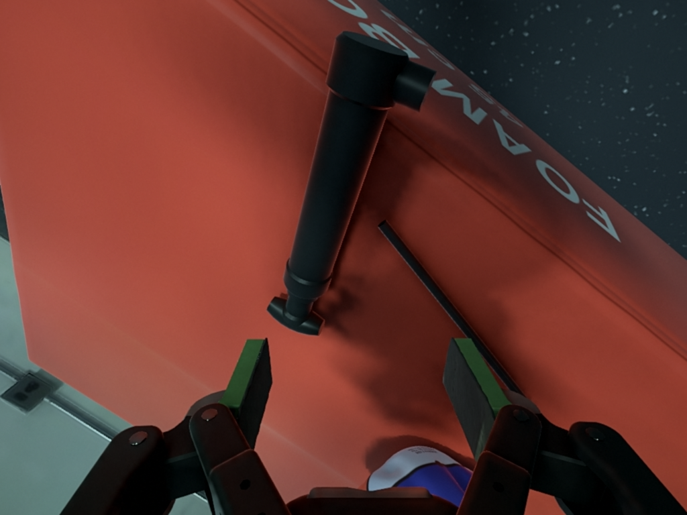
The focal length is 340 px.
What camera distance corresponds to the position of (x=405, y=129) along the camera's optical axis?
20.1cm

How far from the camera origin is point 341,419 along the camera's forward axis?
15.29 inches

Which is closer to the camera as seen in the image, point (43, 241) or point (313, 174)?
point (313, 174)

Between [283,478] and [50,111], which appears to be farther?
[283,478]

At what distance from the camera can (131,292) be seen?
377 mm

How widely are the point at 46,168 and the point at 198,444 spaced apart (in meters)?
0.340

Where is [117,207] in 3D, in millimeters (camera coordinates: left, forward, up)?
(205, 306, 45)

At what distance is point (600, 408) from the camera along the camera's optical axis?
0.852ft

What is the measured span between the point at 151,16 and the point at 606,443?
0.953ft

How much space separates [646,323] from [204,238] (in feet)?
1.088

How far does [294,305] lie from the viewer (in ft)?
0.858

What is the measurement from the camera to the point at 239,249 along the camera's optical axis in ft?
0.940

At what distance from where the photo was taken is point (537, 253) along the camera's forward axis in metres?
0.210

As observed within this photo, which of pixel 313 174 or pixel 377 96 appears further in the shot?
pixel 313 174

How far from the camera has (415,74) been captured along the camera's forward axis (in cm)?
15.1

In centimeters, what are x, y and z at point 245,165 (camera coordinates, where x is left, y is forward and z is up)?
(6.9, 23.8, 6.5)

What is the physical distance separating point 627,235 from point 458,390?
0.355 metres
